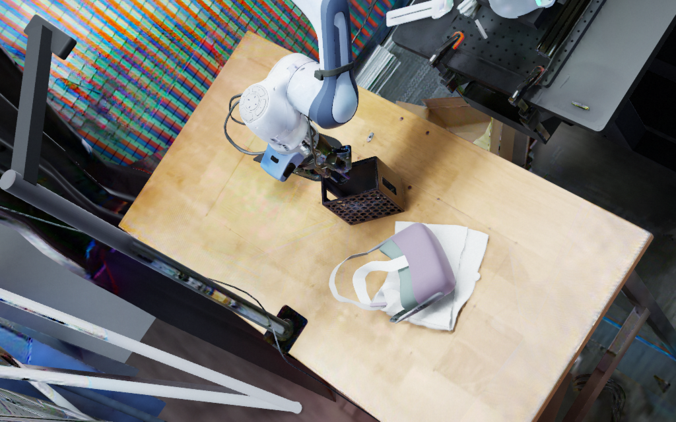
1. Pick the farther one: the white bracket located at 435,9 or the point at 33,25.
The white bracket located at 435,9, by depth.
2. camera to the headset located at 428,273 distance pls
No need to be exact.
It's about 2.2 metres away.
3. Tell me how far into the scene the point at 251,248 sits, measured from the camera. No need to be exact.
2.5 metres.
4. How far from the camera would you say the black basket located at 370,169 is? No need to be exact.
The camera is 2.3 metres from the black basket located at 370,169.
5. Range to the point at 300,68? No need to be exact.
It's roughly 2.0 metres from the lens.
